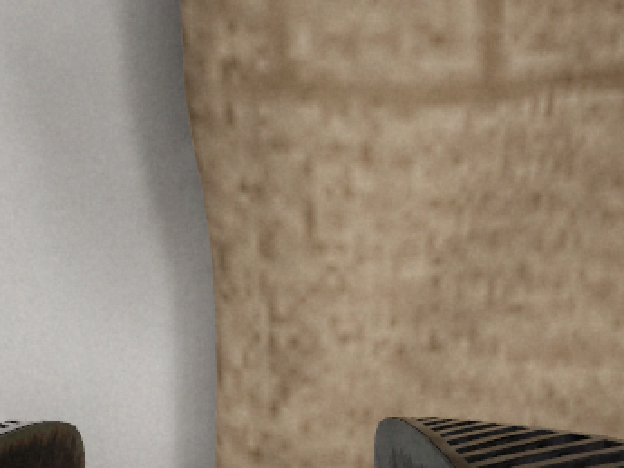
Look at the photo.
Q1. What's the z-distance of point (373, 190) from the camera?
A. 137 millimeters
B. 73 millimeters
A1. A. 137 millimeters

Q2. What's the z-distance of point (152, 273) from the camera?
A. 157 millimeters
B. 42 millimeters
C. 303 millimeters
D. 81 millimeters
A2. A. 157 millimeters

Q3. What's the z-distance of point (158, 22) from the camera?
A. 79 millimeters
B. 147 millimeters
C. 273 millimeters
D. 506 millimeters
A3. B. 147 millimeters

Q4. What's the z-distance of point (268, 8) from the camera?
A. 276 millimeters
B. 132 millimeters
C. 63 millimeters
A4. B. 132 millimeters

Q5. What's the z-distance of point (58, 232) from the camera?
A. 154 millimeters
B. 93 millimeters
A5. A. 154 millimeters

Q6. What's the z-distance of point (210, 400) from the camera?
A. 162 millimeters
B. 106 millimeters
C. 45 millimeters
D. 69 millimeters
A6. A. 162 millimeters

